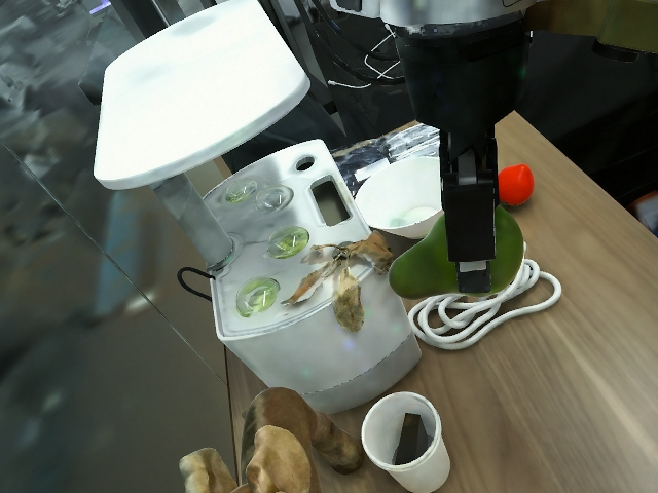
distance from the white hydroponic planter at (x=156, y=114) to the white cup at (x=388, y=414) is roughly 29 cm
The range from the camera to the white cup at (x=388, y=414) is 46 cm.
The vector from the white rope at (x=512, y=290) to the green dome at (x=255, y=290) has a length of 24 cm.
